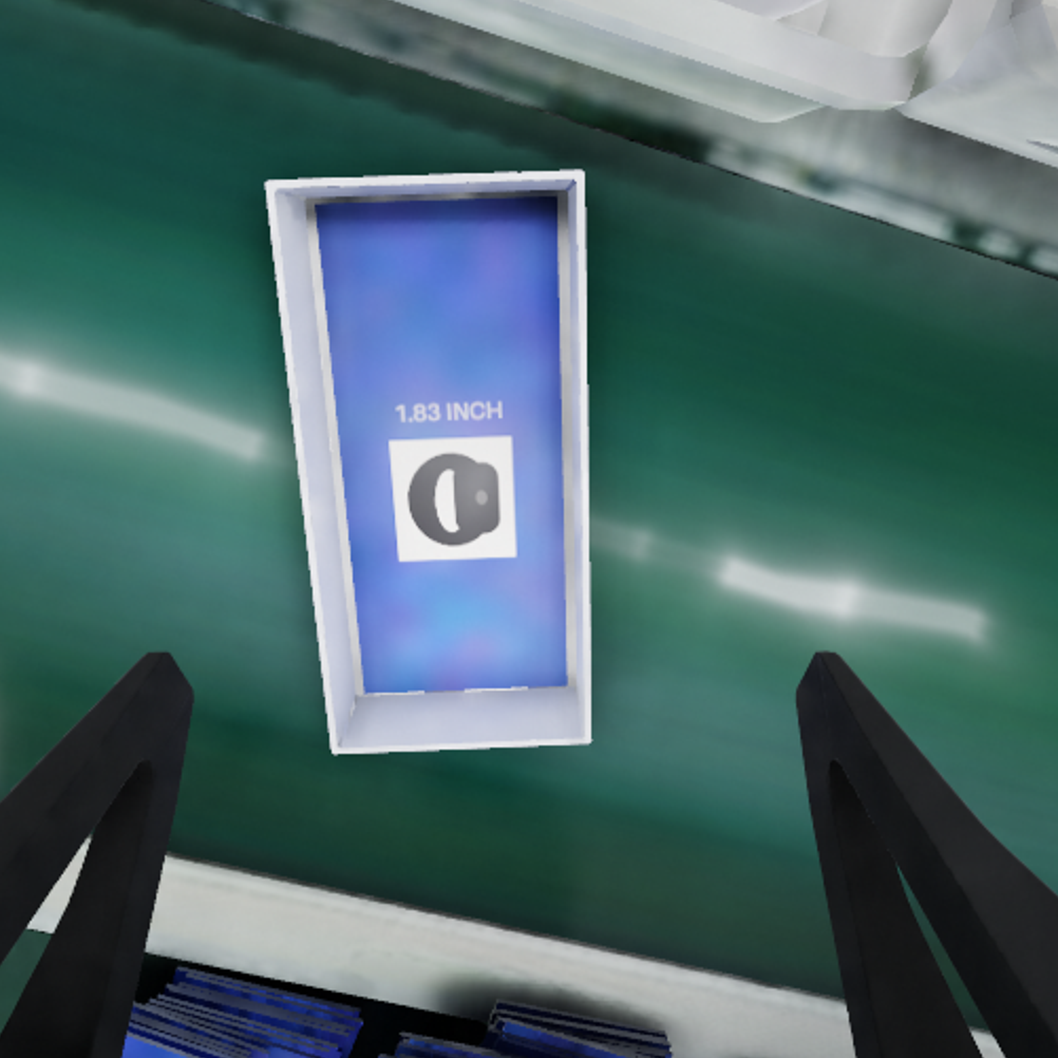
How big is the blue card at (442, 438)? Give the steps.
Real size ≈ 13.6 cm
Opposite edges: (435, 201), (451, 690)
Size in the image = sqrt((451 - 435)^2 + (690 - 201)^2) = 489 px
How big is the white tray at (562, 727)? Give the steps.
Real size ≈ 15.0 cm
Opposite edges: (425, 175), (443, 749)
Size in the image = sqrt((443 - 425)^2 + (749 - 175)^2) = 574 px
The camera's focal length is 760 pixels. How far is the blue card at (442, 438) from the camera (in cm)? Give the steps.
Distance = focal length * real size / size in the image = 760 * 13.6 / 489 = 21.1 cm
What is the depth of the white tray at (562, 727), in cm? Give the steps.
Distance = focal length * real size / size in the image = 760 * 15.0 / 574 = 19.9 cm
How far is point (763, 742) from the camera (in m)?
0.236
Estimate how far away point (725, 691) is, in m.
0.231
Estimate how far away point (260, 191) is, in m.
0.190
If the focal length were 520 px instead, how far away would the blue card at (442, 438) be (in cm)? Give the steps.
Distance = focal length * real size / size in the image = 520 * 13.6 / 489 = 14.5 cm
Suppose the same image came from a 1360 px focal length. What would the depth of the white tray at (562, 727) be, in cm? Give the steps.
Distance = focal length * real size / size in the image = 1360 * 15.0 / 574 = 35.5 cm
